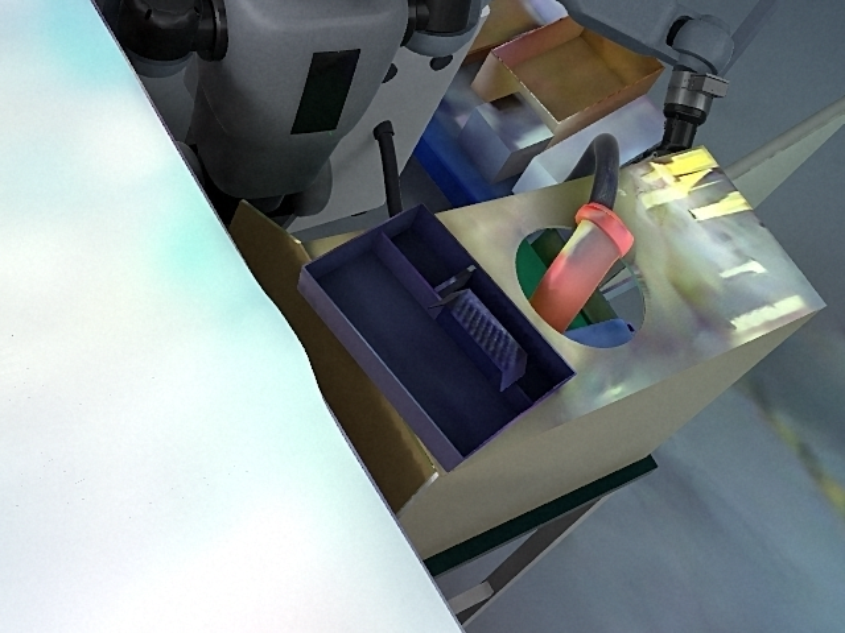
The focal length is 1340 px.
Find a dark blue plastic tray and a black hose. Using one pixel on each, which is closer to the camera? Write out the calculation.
Dark blue plastic tray: pixel (402, 267), depth ≈ 150.3 cm
Black hose: pixel (606, 152), depth ≈ 172.1 cm
Compare the depths: 150.3 < 172.1
Closer: dark blue plastic tray
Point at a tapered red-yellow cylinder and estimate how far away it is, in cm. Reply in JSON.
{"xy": [552, 302], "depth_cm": 164.8}
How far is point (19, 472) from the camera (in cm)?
117.8
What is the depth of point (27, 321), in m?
1.262
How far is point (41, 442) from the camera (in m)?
1.200
